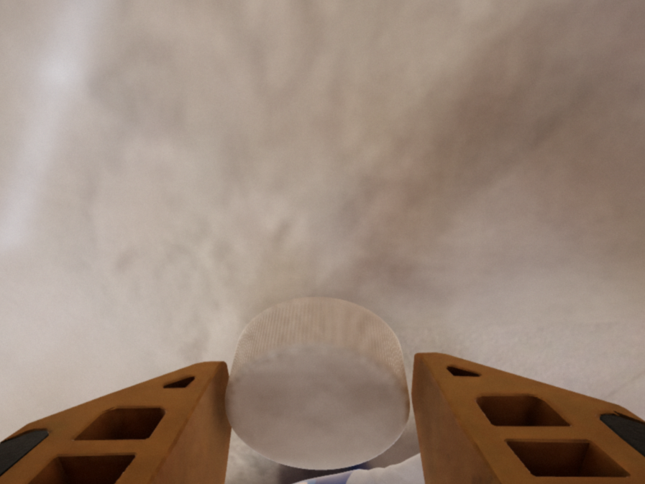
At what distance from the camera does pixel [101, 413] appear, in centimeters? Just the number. 6.9
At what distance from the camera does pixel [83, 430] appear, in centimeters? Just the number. 6.4
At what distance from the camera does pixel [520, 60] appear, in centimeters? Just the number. 9.3
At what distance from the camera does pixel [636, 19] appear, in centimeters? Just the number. 8.8
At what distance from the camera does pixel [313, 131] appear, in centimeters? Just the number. 10.2
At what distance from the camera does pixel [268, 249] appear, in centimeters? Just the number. 11.8
